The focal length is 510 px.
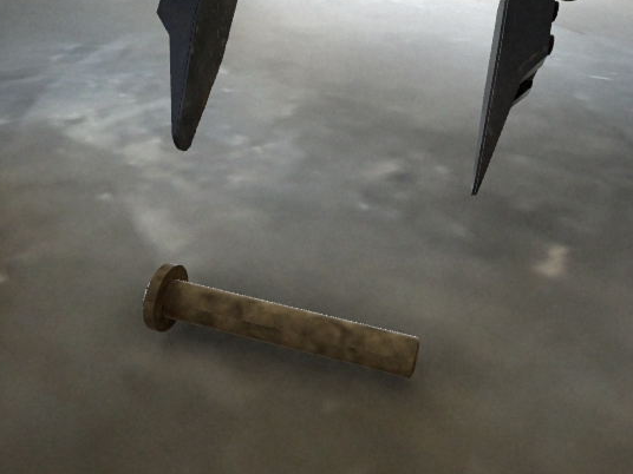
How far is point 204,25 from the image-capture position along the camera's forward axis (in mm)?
145

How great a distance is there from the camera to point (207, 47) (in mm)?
149

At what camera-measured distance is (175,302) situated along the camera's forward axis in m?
0.121

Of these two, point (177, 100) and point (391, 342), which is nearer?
point (391, 342)

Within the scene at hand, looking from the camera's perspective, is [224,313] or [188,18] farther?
[188,18]

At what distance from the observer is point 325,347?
0.115 meters

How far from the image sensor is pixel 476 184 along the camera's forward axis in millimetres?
127

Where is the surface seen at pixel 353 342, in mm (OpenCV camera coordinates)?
(8, 24, 113)

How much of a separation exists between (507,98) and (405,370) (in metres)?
0.070

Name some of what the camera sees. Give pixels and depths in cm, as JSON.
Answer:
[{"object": "rusty bolt", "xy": [322, 331], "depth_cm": 11.5}]

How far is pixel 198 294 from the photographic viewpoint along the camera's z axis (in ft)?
0.399

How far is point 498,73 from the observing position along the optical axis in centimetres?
12.4

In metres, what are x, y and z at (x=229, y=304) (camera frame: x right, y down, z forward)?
(-0.020, 0.016, 0.120)

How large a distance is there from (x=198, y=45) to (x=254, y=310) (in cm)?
7.7

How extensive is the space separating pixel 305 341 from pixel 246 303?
17 mm

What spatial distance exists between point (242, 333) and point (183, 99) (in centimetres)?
6.6

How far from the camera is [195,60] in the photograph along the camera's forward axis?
0.471 ft
